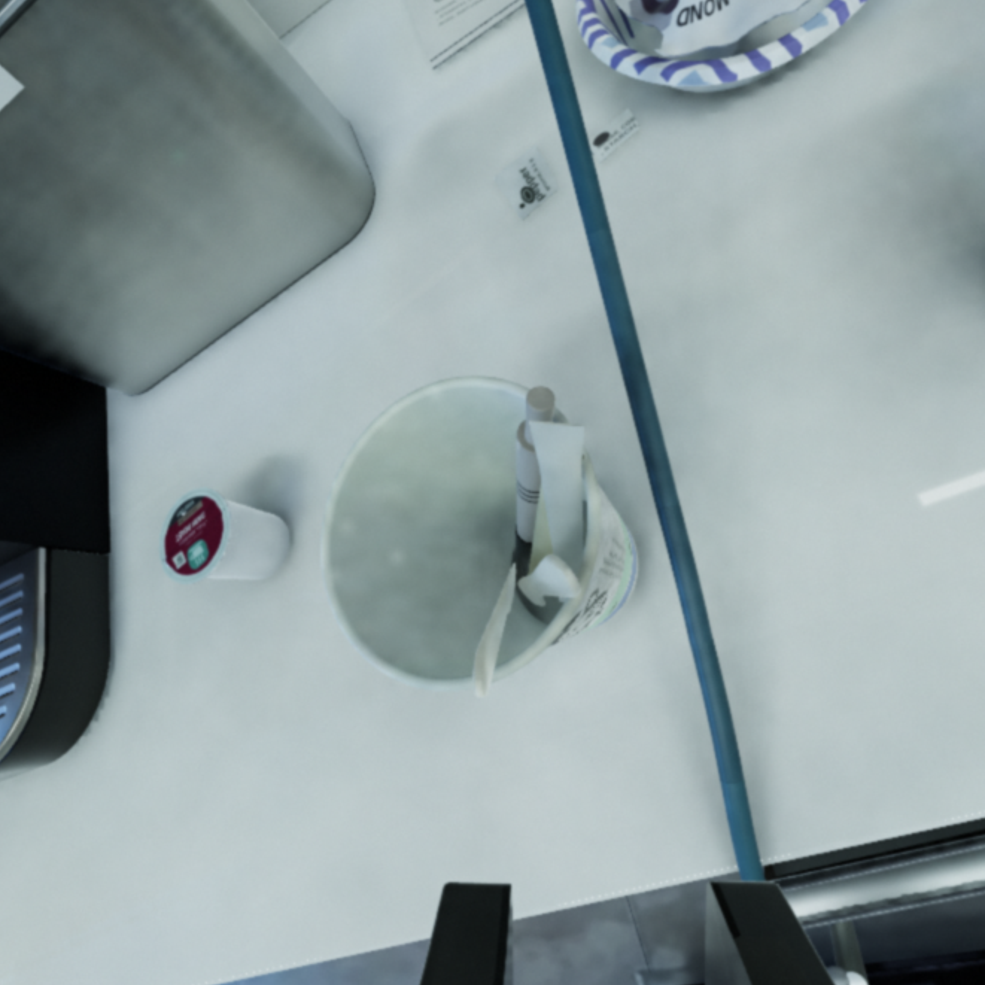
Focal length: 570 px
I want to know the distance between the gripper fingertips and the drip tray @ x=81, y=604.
0.416 m.

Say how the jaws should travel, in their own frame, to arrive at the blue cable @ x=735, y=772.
0.053 m to the right, 0.043 m down, 0.129 m forward.

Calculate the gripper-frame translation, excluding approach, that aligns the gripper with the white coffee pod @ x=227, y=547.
0.169 m to the left, 0.023 m up.

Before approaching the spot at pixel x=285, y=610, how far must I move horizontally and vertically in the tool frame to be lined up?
0.157 m to the left, 0.016 m down.

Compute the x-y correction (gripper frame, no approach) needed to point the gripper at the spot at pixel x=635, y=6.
0.032 m to the right, 0.282 m up.

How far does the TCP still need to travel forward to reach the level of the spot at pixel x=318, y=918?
0.208 m.

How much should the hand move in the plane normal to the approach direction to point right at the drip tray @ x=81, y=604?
0.298 m to the left, 0.019 m down.

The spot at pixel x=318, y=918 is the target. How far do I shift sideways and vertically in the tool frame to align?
0.120 m to the left, 0.153 m down.

